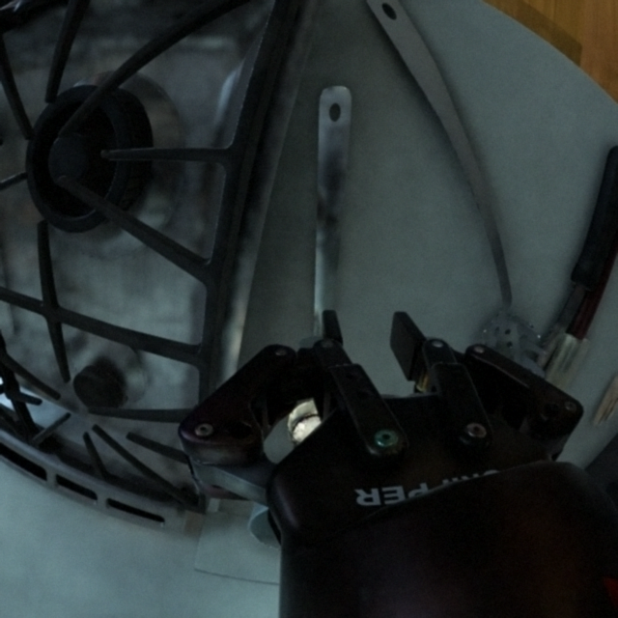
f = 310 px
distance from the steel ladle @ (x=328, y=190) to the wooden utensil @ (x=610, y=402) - 47.2 centimetres
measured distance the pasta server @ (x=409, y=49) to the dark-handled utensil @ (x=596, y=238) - 21.2 centimetres
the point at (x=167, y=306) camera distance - 26.8 centimetres
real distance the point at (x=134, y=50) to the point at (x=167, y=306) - 23.3 centimetres
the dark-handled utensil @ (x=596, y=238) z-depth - 18.0 centimetres
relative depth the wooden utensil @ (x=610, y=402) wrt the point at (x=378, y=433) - 20.8 centimetres
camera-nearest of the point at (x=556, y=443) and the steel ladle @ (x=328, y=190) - the point at (x=556, y=443)
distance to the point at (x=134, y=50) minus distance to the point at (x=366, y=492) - 10.1 centimetres
